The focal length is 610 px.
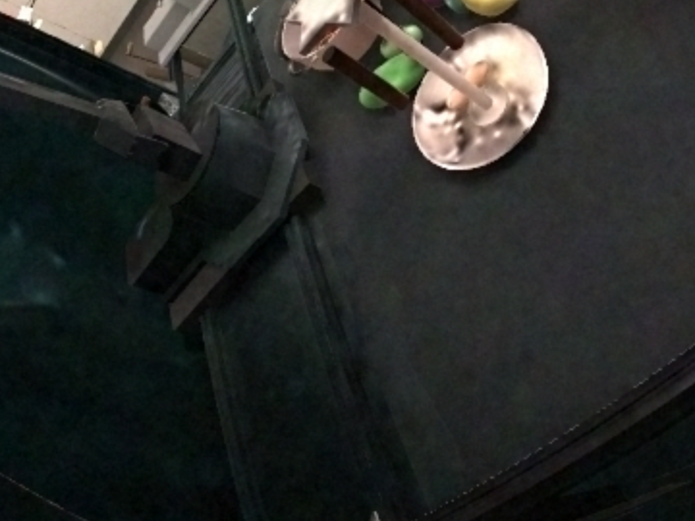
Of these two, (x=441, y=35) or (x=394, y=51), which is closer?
(x=441, y=35)

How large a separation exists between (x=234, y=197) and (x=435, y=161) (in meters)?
0.224

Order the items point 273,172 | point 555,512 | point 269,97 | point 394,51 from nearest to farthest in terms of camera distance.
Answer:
point 394,51 < point 273,172 < point 269,97 < point 555,512

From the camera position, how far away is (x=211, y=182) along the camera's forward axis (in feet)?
1.973

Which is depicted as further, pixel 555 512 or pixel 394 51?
pixel 555 512

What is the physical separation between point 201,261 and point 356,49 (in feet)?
0.967

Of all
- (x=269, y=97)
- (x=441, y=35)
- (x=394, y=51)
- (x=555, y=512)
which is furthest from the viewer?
(x=555, y=512)

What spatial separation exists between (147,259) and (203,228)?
0.077 m

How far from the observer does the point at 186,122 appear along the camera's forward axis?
65.6 cm

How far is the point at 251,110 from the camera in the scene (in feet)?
2.325

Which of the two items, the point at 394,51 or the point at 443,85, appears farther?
the point at 394,51

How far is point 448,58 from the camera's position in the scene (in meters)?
0.532

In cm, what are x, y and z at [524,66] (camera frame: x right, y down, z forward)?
(14.6, -16.2, 47.7)

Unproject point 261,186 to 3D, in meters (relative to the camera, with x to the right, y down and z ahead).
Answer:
(-0.090, -0.077, 0.634)

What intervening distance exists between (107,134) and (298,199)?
0.201 m

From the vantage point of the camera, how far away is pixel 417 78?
0.551 meters

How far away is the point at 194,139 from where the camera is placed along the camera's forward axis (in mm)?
628

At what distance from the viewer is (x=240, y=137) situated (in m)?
0.614

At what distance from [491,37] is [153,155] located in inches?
13.19

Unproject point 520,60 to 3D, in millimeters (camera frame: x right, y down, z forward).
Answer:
(144, -168, 481)

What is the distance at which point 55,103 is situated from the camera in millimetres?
518

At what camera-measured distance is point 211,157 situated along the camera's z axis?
23.33 inches

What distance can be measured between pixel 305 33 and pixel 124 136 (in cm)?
25.6
